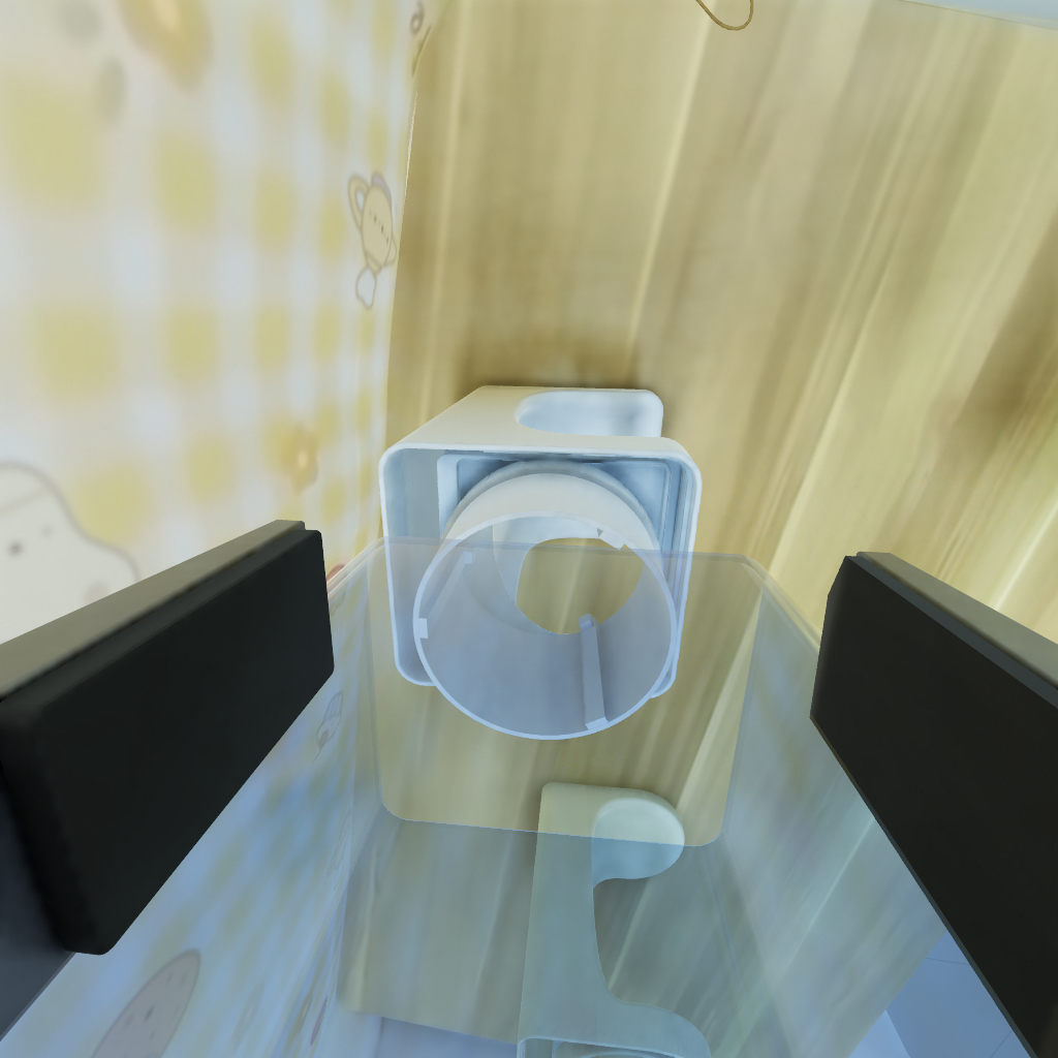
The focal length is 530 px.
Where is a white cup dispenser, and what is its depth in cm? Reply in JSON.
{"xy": [597, 423], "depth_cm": 35.8}
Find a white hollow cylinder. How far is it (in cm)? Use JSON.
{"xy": [617, 514], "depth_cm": 16.7}
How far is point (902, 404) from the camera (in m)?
0.346
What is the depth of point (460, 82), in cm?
30.2
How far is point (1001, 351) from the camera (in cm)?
33.0
